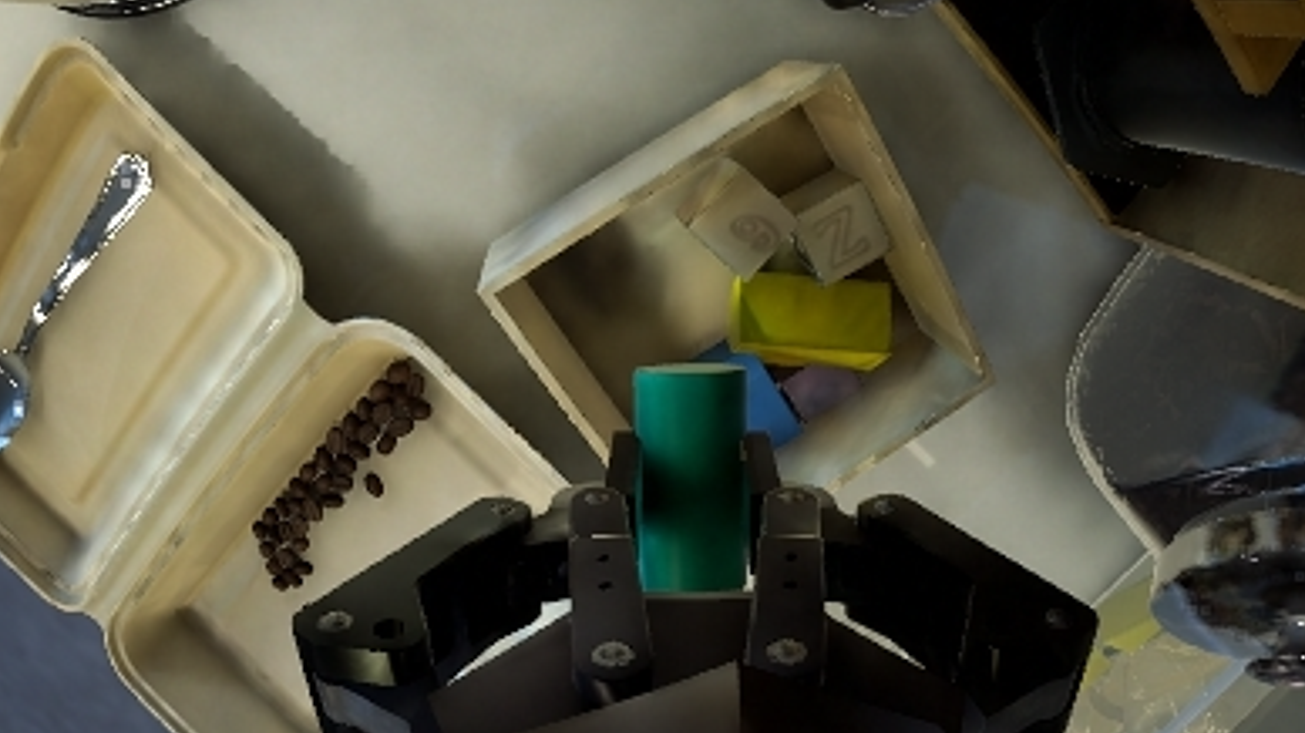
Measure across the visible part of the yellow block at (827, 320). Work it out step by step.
Actual size ≈ 6.2 cm
Edges: (730, 316), (890, 324)
Size in pixels = √((890 − 730)² + (324 − 316)²) = 160 px
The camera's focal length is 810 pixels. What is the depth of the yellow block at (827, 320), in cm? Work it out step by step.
Depth = focal length × actual size / size in pixels = 810 × 6.2 / 160 = 31.4 cm
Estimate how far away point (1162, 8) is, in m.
0.237
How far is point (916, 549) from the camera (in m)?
0.144
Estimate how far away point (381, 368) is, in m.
0.304
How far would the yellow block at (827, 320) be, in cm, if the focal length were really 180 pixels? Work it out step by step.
Depth = focal length × actual size / size in pixels = 180 × 6.2 / 160 = 7.0 cm
